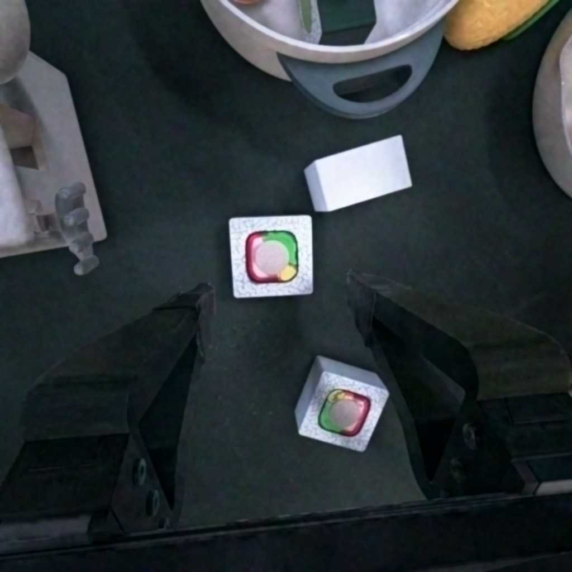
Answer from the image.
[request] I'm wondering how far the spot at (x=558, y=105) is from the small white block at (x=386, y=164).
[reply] approximately 0.079 m
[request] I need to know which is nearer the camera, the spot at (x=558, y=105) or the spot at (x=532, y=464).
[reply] the spot at (x=532, y=464)
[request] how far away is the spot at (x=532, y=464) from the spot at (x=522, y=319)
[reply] approximately 0.173 m
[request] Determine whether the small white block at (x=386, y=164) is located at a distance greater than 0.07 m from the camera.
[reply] yes
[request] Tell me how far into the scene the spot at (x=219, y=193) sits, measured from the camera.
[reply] approximately 0.183 m
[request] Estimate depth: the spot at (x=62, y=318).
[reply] approximately 0.190 m
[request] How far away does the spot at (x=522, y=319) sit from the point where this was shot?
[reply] approximately 0.210 m
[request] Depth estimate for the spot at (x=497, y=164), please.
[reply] approximately 0.191 m
